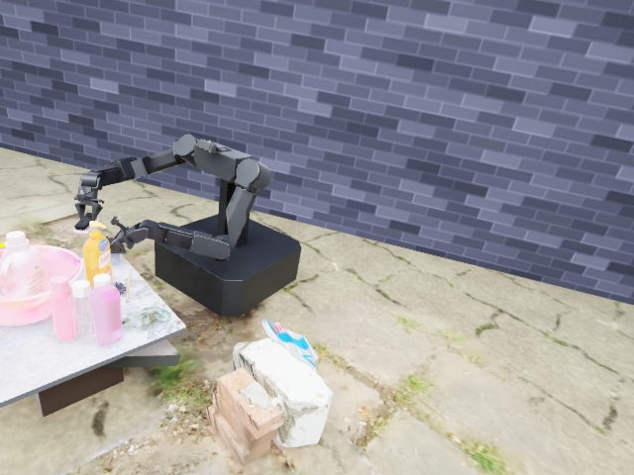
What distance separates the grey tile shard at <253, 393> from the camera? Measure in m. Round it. Roughly 1.3 m.
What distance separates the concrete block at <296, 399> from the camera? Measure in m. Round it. Roughly 1.3 m.
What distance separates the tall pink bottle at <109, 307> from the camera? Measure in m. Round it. Roughly 1.2 m.
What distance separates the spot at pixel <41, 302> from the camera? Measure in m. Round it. Roughly 1.2 m.
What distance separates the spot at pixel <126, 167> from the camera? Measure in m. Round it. Roughly 1.8 m.
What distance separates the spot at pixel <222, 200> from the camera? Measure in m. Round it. Roughly 1.9 m.
